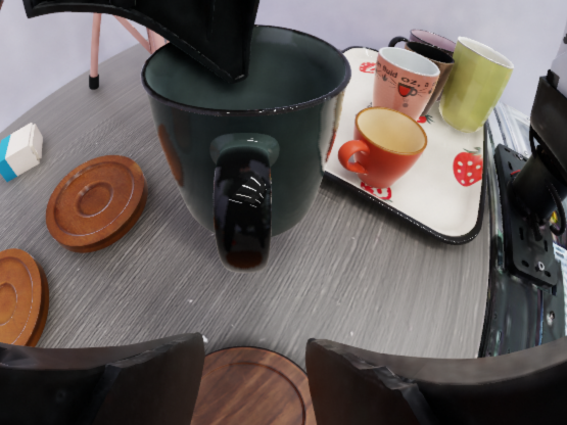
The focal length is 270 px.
* **measured depth of the pale green cup located at (475,86) (centimetres):** 24.7
* **true distance the white blue block located at (17,163) to the pink stand located at (92,84) (centimetres):** 19.3
* **the white blue block located at (17,163) depth estimate (centimetres):** 22.0
* **the brown wood coaster located at (103,187) / the dark green cup located at (250,161) distance (centimetres):** 22.2
* **range to the pink cup located at (399,79) (centimetres):** 22.3
* **depth at the dark green cup located at (250,161) (centimetres):** 7.3
